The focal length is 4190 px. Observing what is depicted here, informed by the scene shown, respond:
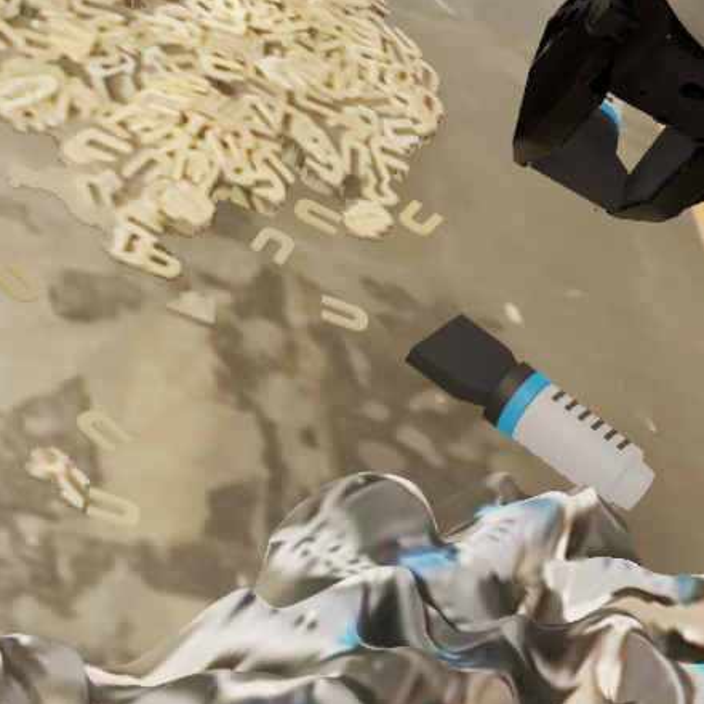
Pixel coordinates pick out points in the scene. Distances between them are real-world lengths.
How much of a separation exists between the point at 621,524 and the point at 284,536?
87mm

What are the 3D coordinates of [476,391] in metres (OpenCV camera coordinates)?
(0.027, 0.009, 0.916)

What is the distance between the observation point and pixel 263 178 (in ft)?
3.126

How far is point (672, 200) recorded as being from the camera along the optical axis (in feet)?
3.107

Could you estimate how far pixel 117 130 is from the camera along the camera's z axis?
945mm

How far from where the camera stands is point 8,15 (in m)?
0.960

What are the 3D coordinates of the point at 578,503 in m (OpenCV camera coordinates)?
(0.048, 0.032, 0.882)

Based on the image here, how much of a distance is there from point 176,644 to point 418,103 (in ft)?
0.767

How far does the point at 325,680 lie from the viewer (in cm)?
79.1

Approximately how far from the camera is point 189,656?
2.650ft

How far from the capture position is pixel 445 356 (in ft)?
3.022

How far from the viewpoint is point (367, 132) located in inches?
38.80

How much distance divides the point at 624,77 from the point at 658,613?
0.377 feet

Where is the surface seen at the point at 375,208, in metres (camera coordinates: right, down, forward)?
(0.005, -0.033, 0.971)

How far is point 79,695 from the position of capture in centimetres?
77.8
